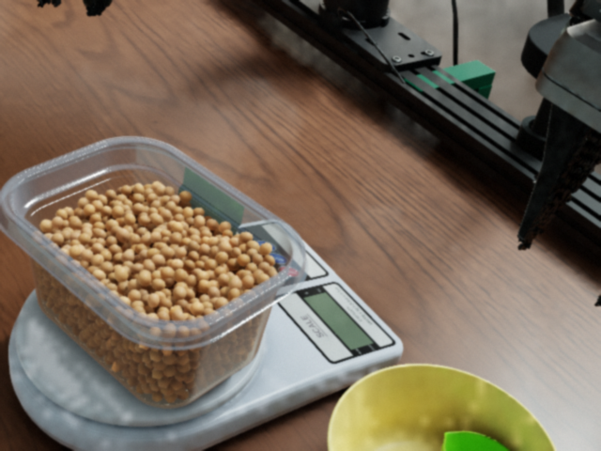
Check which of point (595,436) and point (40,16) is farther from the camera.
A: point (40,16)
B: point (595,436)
A: point (40,16)
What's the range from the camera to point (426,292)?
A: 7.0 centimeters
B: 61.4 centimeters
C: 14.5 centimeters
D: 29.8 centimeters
B: 61.4 centimeters
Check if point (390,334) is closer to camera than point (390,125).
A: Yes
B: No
A: Yes
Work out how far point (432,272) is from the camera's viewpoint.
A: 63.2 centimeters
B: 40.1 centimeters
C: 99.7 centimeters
A: 63.2 centimeters
